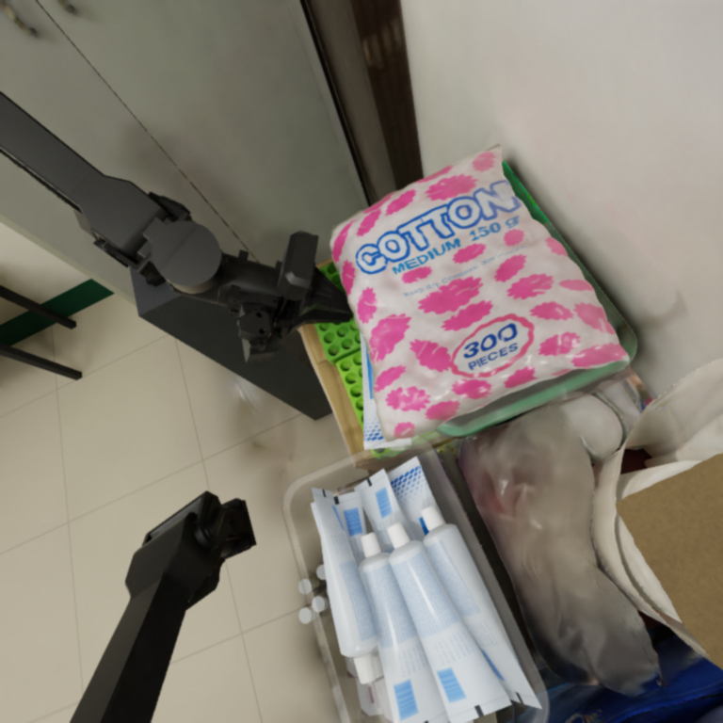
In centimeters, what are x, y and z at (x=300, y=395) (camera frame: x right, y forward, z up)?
(-18.6, 127.3, -10.5)

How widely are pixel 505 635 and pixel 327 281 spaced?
0.384m

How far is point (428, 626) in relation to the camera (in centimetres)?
37.2

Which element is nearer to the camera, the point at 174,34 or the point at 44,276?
the point at 174,34

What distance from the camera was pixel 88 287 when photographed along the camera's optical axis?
6.197ft

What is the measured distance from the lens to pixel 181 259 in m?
0.361

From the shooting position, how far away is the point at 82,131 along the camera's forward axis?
90.1cm

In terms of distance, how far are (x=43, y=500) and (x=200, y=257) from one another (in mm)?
1875

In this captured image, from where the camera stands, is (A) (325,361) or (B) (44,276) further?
(B) (44,276)

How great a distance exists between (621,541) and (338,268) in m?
0.366

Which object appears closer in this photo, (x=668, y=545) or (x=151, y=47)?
(x=668, y=545)

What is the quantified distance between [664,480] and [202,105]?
1101 millimetres

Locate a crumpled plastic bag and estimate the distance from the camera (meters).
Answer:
[552,510], 0.388 meters

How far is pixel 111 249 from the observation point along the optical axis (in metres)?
0.417

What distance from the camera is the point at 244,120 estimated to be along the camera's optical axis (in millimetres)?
1013

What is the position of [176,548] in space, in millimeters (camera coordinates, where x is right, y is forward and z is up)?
(-172, 387, -174)

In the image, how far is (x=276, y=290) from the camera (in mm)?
457

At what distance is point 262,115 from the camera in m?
1.020
